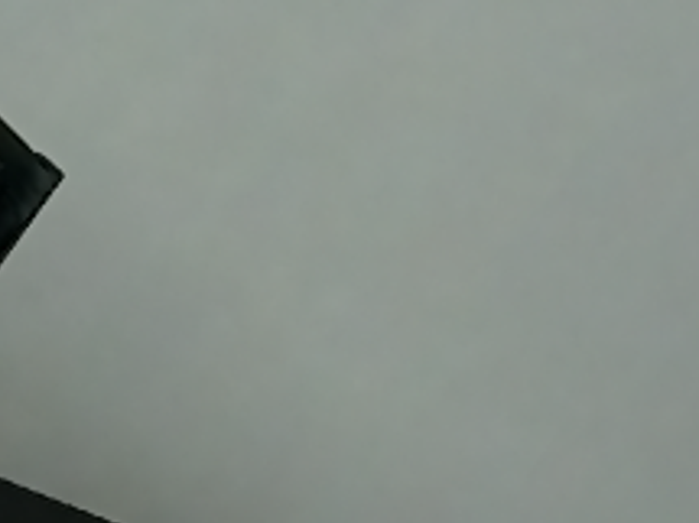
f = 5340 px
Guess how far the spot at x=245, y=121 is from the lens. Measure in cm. 299 centimetres
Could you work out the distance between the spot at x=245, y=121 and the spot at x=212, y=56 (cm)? 5 centimetres
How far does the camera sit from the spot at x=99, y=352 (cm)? 314 centimetres
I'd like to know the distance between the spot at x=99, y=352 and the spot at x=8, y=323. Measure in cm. 6 centimetres
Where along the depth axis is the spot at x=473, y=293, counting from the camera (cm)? 305 centimetres
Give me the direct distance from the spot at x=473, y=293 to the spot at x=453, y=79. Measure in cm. 16 centimetres
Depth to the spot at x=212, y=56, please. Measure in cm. 296 centimetres
